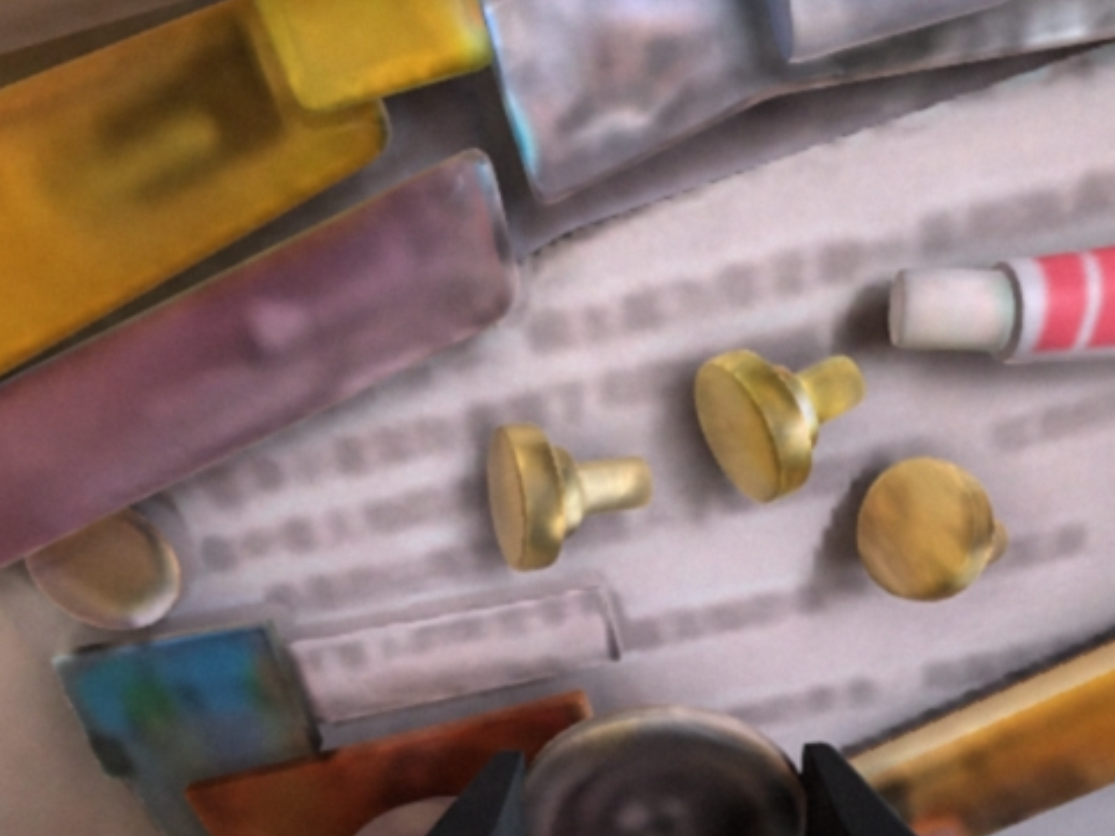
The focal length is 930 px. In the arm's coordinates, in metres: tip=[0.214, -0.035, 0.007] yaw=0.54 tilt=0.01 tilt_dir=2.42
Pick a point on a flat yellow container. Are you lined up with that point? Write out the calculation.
Flat yellow container: pixel (107, 137)
Spot straight below the gripper: (660, 633)
Offset right in the picture ~ -0.051 m
Offset up in the picture ~ 0.070 m
Picture right, in the arm's axes = (cos(yaw), sin(yaw)) = (cos(0.54), sin(0.54)) = (0.858, 0.514)
Picture up, in the arm's axes = (-sin(yaw), cos(yaw)) = (-0.514, 0.858)
Move = offset right * picture right + offset up * picture up = -0.051 * (0.858, 0.514) + 0.070 * (-0.514, 0.858) = (-0.080, 0.034) m
New position = tip + move = (0.214, -0.035) + (-0.080, 0.034) = (0.134, -0.001) m
Length of the move = sqrt((-0.080)**2 + 0.034**2) = 0.087 m
Lined up (within 0.02 m)? 0.087 >= 0.02, so no
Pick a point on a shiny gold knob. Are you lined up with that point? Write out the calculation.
Shiny gold knob: pixel (759, 415)
Spot straight below the gripper: (660, 633)
Offset right in the picture ~ 0.011 m
Offset up in the picture ~ 0.041 m
Picture right, in the arm's axes = (cos(yaw), sin(yaw)) = (cos(0.54), sin(0.54)) = (0.858, 0.514)
Picture up, in the arm's axes = (-sin(yaw), cos(yaw)) = (-0.514, 0.858)
Move = offset right * picture right + offset up * picture up = 0.011 * (0.858, 0.514) + 0.041 * (-0.514, 0.858) = (-0.012, 0.041) m
New position = tip + move = (0.214, -0.035) + (-0.012, 0.041) = (0.202, 0.006) m
Length of the move = sqrt((-0.012)**2 + 0.041**2) = 0.043 m
Lined up (within 0.02 m)? 0.043 >= 0.02, so no
